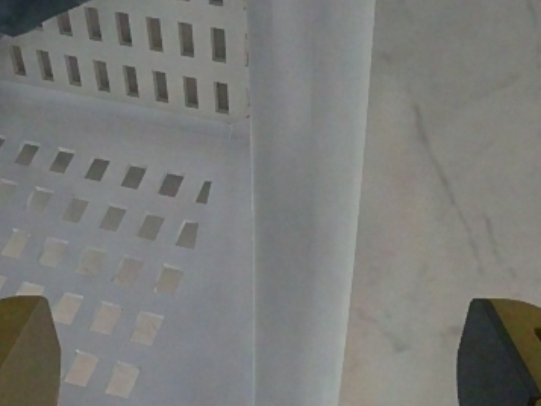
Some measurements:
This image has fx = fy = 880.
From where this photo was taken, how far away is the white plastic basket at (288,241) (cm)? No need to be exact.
11 cm
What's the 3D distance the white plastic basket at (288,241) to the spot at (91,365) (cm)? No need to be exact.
25 cm
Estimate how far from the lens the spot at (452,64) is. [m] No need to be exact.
0.21 m
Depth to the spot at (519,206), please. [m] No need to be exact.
0.23 m
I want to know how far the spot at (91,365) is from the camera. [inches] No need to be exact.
14 in
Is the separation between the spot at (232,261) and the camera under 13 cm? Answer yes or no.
No
